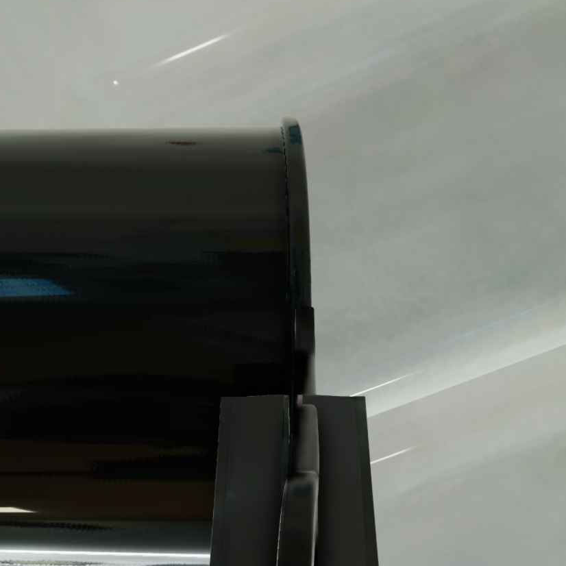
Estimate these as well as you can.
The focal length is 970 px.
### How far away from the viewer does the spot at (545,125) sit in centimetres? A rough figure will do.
around 41 centimeters

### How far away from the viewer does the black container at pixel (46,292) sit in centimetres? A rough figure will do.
around 13 centimeters

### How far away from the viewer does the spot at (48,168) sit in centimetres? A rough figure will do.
around 14 centimeters

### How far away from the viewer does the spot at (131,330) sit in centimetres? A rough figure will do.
around 13 centimeters

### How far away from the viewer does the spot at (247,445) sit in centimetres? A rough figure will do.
around 10 centimeters

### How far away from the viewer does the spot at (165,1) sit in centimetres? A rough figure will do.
around 44 centimeters

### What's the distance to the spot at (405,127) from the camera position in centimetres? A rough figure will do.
around 43 centimeters

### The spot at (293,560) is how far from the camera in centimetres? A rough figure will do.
around 7 centimeters

